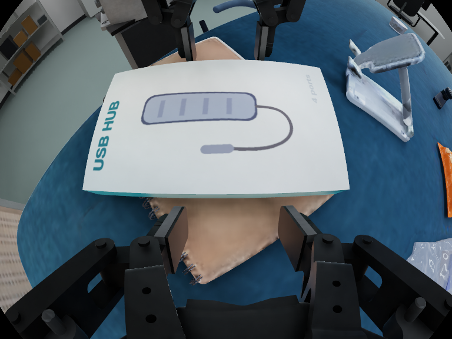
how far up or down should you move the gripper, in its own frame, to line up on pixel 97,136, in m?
Up by 0.055 m

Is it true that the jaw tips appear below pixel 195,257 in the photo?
No

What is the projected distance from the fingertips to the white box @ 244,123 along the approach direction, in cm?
About 2.4 cm

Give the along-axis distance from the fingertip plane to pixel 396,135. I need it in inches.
About 2.4 in

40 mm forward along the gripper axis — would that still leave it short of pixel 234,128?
No

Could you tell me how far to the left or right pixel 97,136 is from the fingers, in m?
Left by 0.106 m

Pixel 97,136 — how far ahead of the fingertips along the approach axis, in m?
About 0.024 m

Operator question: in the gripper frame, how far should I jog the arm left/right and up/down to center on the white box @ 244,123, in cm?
Right by 0.8 cm and up by 5.9 cm

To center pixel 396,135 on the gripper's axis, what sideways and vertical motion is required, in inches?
Right by 8.2 in and up by 2.5 in

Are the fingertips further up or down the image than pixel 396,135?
Down

